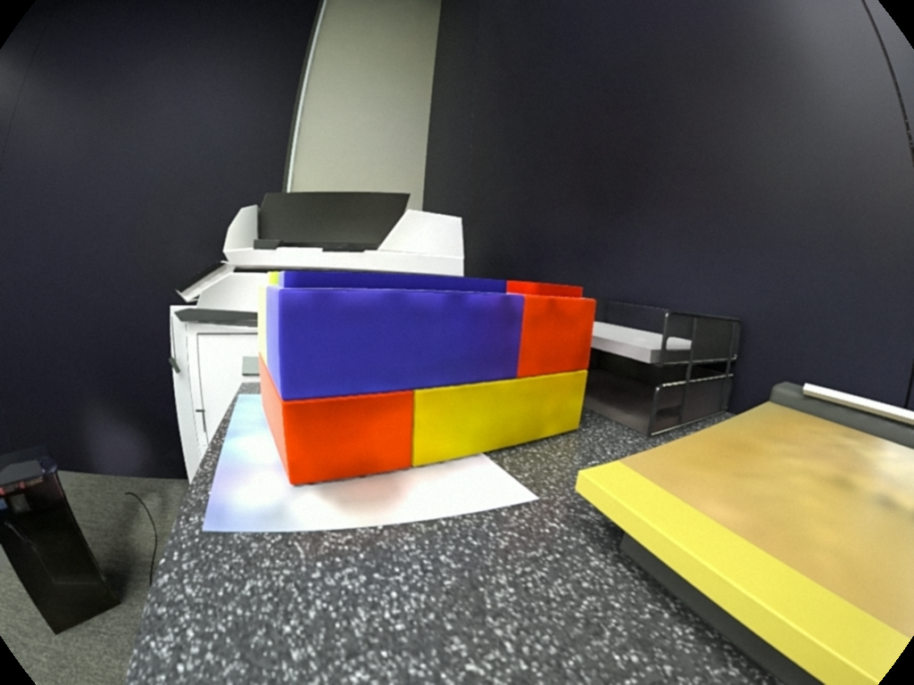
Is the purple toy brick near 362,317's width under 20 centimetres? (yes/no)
Yes
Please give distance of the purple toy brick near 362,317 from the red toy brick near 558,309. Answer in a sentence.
It's about 17.4 centimetres.
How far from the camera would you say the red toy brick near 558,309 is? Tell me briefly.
Maybe 32.2 centimetres.
